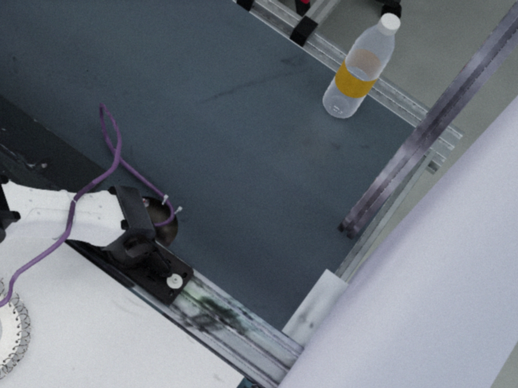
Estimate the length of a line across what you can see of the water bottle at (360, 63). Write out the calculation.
True span ≈ 5.9 cm
Edges: (347, 54), (379, 75)
Span in the image = √((379 − 347)² + (75 − 54)²) = 38 px
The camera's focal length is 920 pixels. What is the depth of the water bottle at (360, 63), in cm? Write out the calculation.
Distance from the camera = focal length × true span / span in the image = 920 × 5.9 / 38 = 142.8 cm
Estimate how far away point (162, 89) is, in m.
1.51
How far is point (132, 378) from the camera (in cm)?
132.0
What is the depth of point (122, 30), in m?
1.54
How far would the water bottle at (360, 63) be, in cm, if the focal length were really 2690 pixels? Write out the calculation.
Distance from the camera = focal length × true span / span in the image = 2690 × 5.9 / 38 = 417.7 cm
